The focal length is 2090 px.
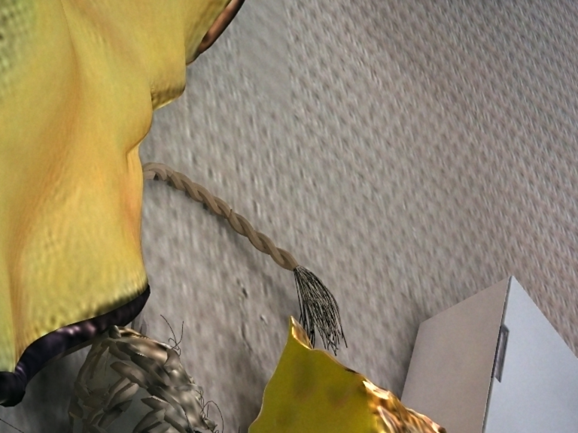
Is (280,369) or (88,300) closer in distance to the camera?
(88,300)

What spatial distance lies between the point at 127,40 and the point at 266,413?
11.3cm

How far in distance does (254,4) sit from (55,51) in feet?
0.783

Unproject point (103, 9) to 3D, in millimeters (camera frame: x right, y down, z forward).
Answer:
(-53, -59, 591)

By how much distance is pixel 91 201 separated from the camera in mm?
543

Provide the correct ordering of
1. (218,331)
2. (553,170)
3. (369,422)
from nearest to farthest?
(369,422)
(218,331)
(553,170)

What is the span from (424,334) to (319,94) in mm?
98

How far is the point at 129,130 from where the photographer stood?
577 millimetres

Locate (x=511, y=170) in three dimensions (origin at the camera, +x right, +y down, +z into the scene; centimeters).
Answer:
(9.3, -1.9, 87.3)

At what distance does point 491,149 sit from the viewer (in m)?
0.866

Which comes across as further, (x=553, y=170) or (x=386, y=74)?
(x=553, y=170)

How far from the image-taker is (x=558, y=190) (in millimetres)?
903

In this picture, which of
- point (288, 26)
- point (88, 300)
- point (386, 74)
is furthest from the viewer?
point (386, 74)

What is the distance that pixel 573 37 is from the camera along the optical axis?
1.021 metres

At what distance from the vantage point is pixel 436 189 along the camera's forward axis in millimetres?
801

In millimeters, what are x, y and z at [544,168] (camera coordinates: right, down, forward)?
(111, -21, 903)

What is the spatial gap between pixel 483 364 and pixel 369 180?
0.107m

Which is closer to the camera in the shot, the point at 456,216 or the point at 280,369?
the point at 280,369

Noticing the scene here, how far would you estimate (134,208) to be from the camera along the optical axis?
0.575 meters

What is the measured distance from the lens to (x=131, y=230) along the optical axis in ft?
1.850

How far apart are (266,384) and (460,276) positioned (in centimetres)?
17.2

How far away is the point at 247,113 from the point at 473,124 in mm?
188

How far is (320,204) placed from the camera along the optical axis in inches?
28.04
